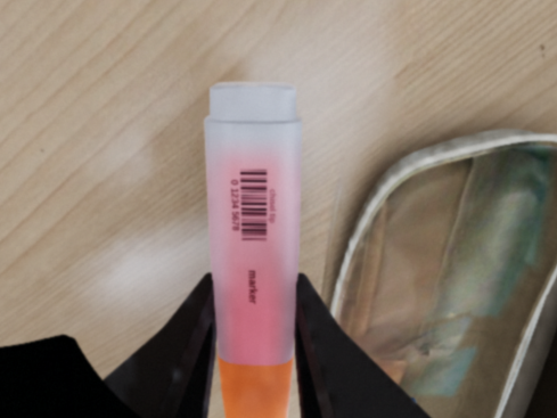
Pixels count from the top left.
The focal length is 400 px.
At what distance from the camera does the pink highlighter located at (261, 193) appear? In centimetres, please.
10.2 centimeters

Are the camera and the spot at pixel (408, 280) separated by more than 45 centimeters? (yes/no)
No

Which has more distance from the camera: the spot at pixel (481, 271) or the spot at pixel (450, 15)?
The spot at pixel (481, 271)

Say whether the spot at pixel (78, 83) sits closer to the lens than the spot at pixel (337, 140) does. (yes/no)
Yes

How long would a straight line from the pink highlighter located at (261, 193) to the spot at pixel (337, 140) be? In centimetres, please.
8.8 centimeters

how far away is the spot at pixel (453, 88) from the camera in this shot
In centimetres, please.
18.0 centimeters

